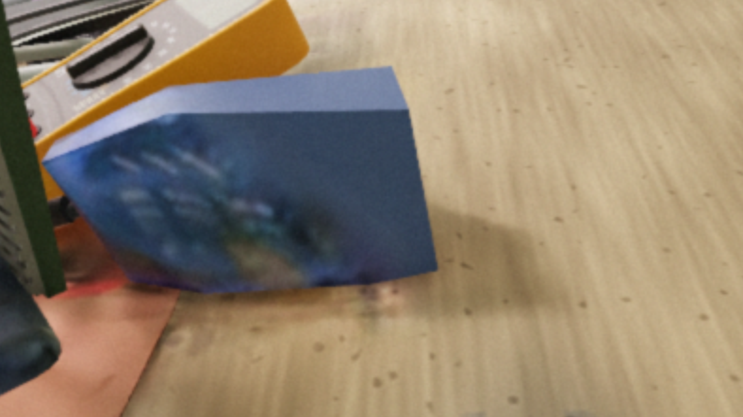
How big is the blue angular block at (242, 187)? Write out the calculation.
Actual size ≈ 12.1 cm
Edge pixels: (72, 203), (420, 171)
Size in pixels = √((420 - 72)² + (203 - 171)²) = 349 px
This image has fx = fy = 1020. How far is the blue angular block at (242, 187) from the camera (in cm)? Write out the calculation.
Depth = focal length · actual size / size in pixels = 1020 · 12.1 / 349 = 35.4 cm
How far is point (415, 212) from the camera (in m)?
0.338
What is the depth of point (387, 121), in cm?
33.6
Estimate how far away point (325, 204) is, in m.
0.340
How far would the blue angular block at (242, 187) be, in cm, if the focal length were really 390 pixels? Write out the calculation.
Depth = focal length · actual size / size in pixels = 390 · 12.1 / 349 = 13.5 cm
